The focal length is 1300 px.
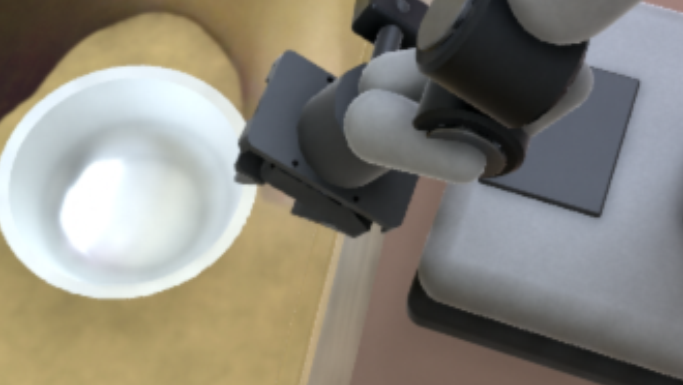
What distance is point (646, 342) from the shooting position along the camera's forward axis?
57.75 inches

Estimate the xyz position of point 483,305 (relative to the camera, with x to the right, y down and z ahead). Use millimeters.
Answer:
(164, 130, 1511)

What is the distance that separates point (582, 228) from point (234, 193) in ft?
2.44

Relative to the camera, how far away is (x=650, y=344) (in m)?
1.47

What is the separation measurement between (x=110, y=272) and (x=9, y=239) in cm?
7.4

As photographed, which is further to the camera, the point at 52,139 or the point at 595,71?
the point at 595,71

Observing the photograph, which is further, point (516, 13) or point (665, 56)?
point (665, 56)

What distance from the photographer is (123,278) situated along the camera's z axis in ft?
2.83

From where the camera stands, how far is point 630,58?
64.02 inches

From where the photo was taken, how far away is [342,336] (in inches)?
54.23

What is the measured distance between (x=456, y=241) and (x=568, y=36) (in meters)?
0.97

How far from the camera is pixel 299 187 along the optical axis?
72.3 cm

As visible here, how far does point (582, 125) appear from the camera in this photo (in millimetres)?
1576

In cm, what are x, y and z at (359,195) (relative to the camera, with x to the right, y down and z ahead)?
(1.0, 0.2, 72.1)

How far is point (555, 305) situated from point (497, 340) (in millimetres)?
113

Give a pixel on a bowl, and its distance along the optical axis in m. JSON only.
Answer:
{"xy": [98, 143], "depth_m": 0.907}

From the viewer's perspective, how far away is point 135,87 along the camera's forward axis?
0.89m

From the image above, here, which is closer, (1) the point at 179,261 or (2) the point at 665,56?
(1) the point at 179,261
